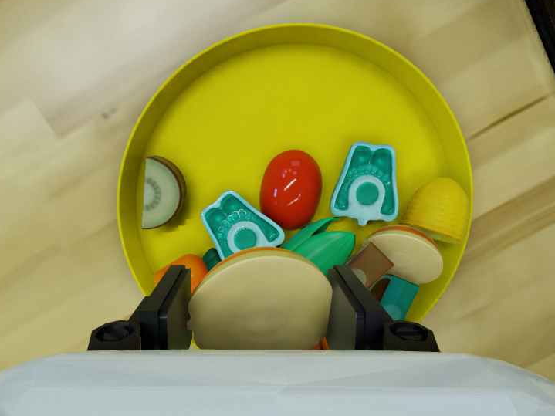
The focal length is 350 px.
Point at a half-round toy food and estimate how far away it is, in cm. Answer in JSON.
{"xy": [160, 175], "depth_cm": 23.3}
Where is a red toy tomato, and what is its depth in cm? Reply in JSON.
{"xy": [298, 173], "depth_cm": 23.7}
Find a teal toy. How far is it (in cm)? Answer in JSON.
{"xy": [372, 171], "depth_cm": 24.3}
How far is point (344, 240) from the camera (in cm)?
22.9
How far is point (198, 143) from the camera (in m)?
0.253
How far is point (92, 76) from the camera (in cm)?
24.8
